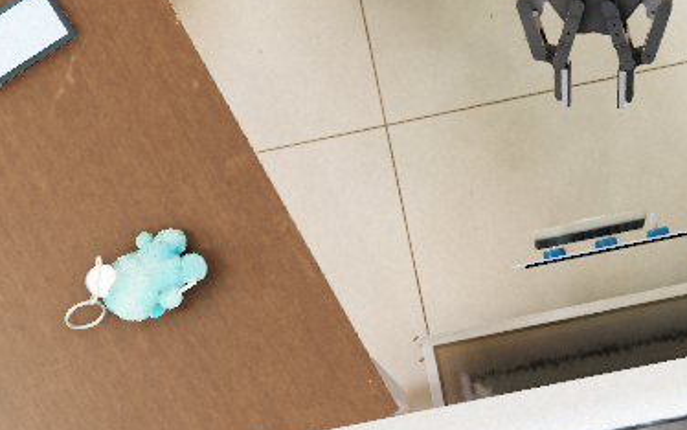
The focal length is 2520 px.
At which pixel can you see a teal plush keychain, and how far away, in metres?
(127, 282), 2.413 metres

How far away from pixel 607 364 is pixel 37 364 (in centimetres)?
92.9

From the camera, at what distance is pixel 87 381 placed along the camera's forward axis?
2.459m

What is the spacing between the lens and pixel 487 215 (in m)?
3.180

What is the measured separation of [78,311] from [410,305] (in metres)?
0.791

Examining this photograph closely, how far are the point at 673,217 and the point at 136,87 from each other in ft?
3.032

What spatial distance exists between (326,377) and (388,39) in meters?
0.866

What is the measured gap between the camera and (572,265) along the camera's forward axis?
3164mm

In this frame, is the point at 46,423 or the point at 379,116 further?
the point at 379,116

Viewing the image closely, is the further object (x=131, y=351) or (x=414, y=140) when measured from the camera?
(x=414, y=140)

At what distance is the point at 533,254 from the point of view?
317.0cm

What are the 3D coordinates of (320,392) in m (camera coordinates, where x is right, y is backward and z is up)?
(-0.022, -2.437, -0.171)

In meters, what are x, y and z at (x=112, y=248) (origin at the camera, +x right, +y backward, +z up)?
(-0.226, -2.469, -0.033)

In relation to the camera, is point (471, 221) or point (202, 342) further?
point (471, 221)

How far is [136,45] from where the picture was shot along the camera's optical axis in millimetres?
2485

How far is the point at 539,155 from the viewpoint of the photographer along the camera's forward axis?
3181 millimetres

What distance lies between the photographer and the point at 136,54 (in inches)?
97.82

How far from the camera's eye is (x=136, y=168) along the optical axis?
2.474 m
